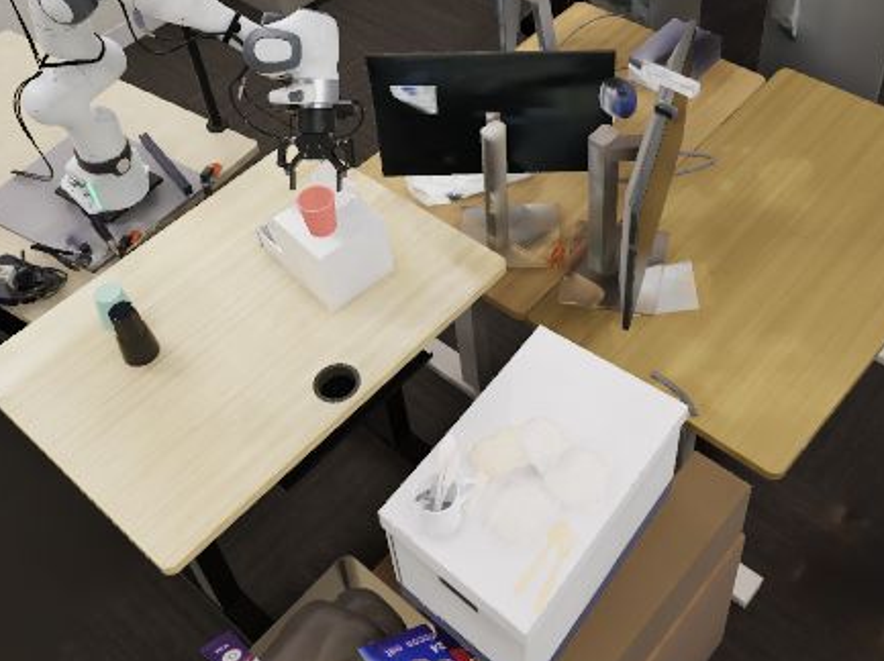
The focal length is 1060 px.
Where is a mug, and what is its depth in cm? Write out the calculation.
Position in the image: (446, 515)
Opposite edges: (419, 526), (469, 496)
Span in pixels = sqrt((469 - 419)**2 + (526 - 496)**2) = 58 px
Real span ~ 9.6 cm
Distance from the camera = focal length * real span / span in pixels = 1060 * 9.6 / 58 = 175.4 cm
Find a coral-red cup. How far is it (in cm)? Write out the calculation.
Position in the image: (315, 207)
Opposite edges: (314, 185), (319, 238)
Span in pixels = sqrt((319 - 314)**2 + (238 - 185)**2) = 53 px
Real span ~ 10.5 cm
Distance from the camera = focal length * real span / span in pixels = 1060 * 10.5 / 53 = 210.0 cm
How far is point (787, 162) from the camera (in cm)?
265.1
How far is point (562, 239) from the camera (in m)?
2.518
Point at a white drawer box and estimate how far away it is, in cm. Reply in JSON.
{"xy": [364, 264], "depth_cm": 217.2}
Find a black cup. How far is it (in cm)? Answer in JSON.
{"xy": [129, 337], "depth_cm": 206.5}
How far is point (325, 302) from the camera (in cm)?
218.7
